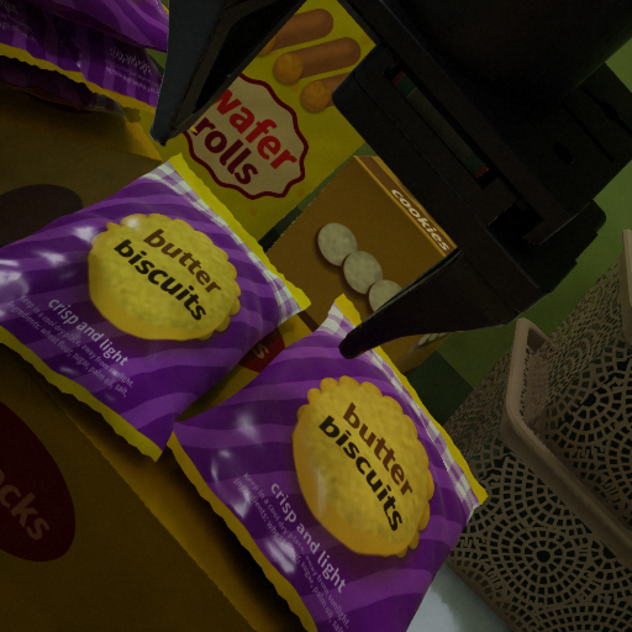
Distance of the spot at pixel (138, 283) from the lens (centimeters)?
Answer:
approximately 39.4 cm
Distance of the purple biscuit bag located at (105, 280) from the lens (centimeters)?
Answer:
approximately 38.1 cm
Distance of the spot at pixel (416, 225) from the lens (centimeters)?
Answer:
approximately 81.8 cm
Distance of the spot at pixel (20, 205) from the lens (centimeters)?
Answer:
approximately 59.1 cm
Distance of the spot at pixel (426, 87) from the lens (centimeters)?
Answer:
approximately 29.7 cm
